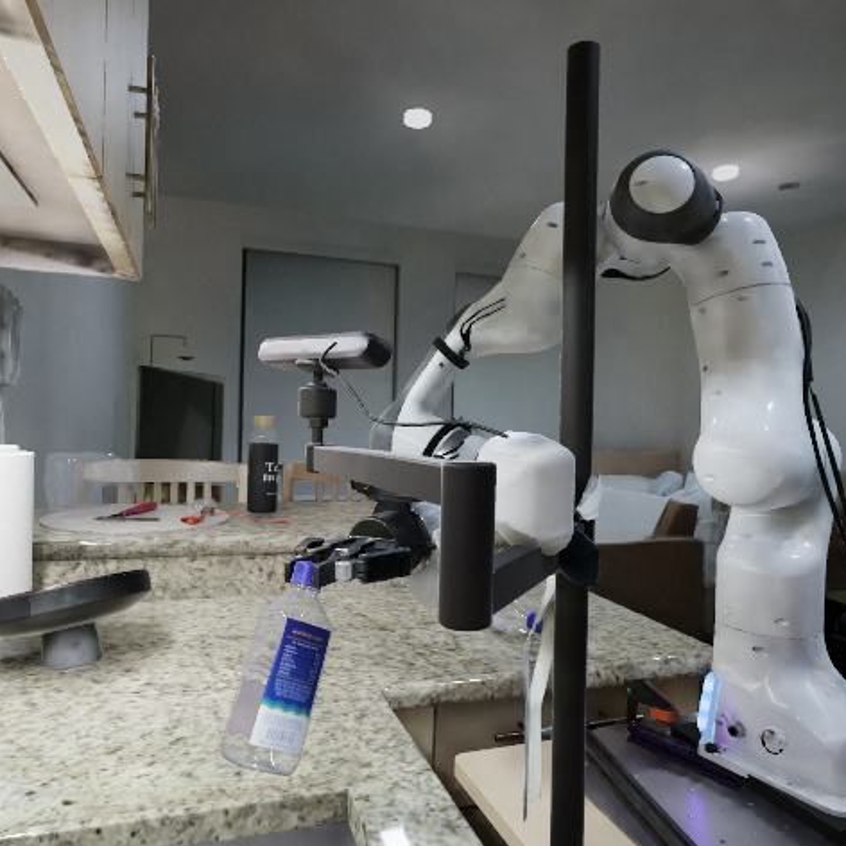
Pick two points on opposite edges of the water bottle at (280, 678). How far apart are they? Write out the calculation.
Physical span ≈ 6.9 cm
Edges: (243, 668), (318, 688)
Apparent span = √((318 - 243)² + (688 - 668)²) = 78 px
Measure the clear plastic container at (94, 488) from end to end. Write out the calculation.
Physical span ≈ 19.7 cm
Edges: (43, 483), (135, 483)
Apparent span = 135 - 43 = 92 px
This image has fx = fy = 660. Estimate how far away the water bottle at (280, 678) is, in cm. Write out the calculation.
Depth = focal length · physical span / apparent span = 660 · 6.9 / 78 = 58.4 cm
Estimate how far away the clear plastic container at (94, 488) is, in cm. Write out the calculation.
Depth = focal length · physical span / apparent span = 660 · 19.7 / 92 = 141.3 cm
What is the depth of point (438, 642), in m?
1.03
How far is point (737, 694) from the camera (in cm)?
72.8
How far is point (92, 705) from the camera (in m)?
0.78
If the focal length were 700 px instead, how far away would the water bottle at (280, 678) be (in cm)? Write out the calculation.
Depth = focal length · physical span / apparent span = 700 · 6.9 / 78 = 61.9 cm
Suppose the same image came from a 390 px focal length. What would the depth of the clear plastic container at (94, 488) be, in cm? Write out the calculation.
Depth = focal length · physical span / apparent span = 390 · 19.7 / 92 = 83.5 cm
